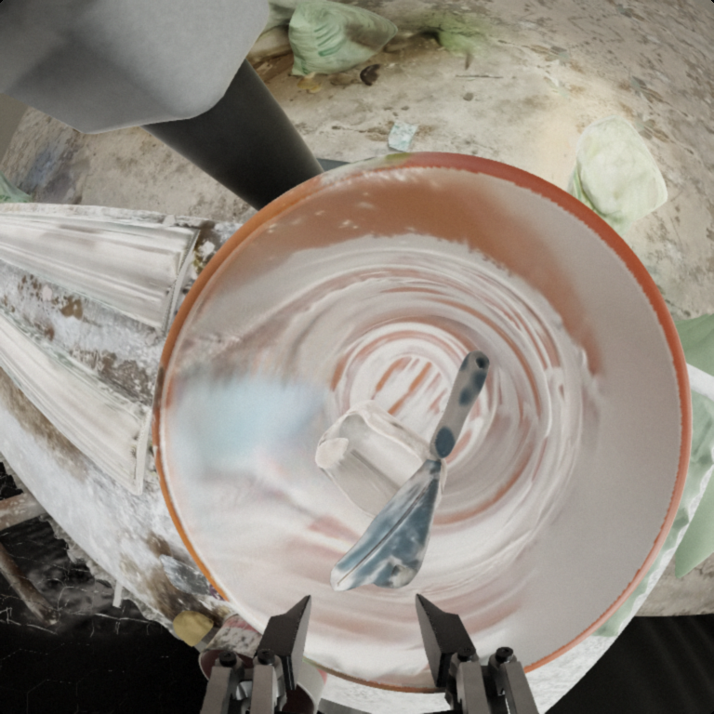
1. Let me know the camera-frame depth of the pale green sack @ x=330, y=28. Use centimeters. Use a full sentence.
The range from the camera to the pale green sack @ x=330, y=28 is 93.0 centimeters.
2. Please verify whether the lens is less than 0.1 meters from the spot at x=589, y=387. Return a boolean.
False
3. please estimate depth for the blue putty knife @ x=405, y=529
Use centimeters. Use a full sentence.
The blue putty knife @ x=405, y=529 lies at roughly 21.2 centimeters from the camera.
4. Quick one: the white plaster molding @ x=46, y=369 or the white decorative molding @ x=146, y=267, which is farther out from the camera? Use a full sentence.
Between the white decorative molding @ x=146, y=267 and the white plaster molding @ x=46, y=369, the object deeper in the scene is the white plaster molding.
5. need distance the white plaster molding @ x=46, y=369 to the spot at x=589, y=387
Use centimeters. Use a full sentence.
The distance separating the white plaster molding @ x=46, y=369 and the spot at x=589, y=387 is roughly 70.4 centimeters.
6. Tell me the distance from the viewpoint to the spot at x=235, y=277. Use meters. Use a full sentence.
The estimated depth of the spot at x=235, y=277 from the camera is 0.168 meters.
